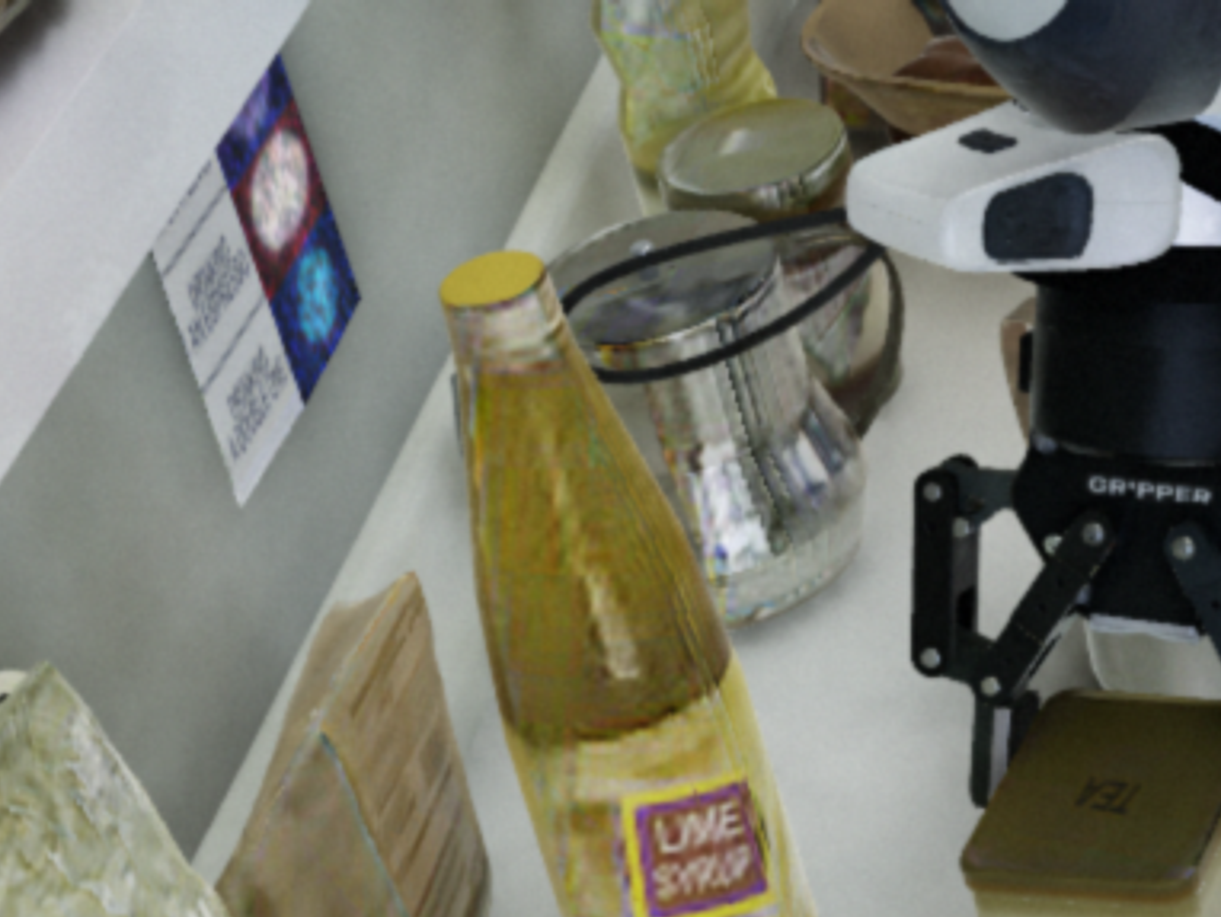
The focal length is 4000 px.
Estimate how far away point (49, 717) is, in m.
1.055
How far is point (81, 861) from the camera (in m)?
1.055
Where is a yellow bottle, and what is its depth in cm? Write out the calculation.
Pixel: (650, 733)
Endpoints: (508, 750), (744, 678)
Size in pixels = √((744 - 508)² + (750 - 678)²) = 247 px
Actual size ≈ 7.4 cm
Distance = focal length × actual size / size in pixels = 4000 × 7.4 / 247 = 119.8 cm
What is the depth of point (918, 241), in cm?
104.5
